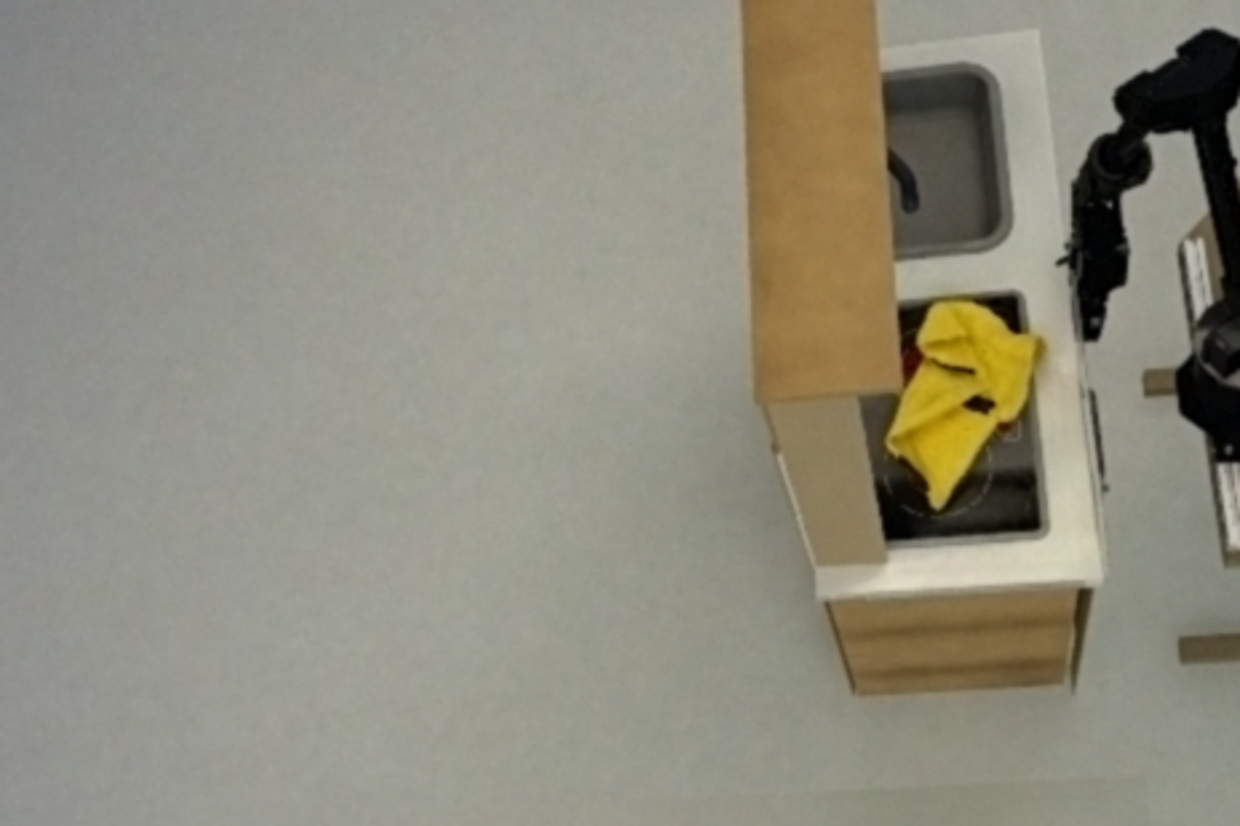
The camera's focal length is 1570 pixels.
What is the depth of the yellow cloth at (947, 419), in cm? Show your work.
True size ≈ 18.9 cm
Edges: (922, 477), (994, 315)
Size in pixels = √((994 − 922)² + (477 − 315)²) = 177 px
Depth = focal length × true size / size in pixels = 1570 × 18.9 / 177 = 167.6 cm
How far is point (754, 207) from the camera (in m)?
1.25
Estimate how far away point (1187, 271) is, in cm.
162.2
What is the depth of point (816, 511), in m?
1.44
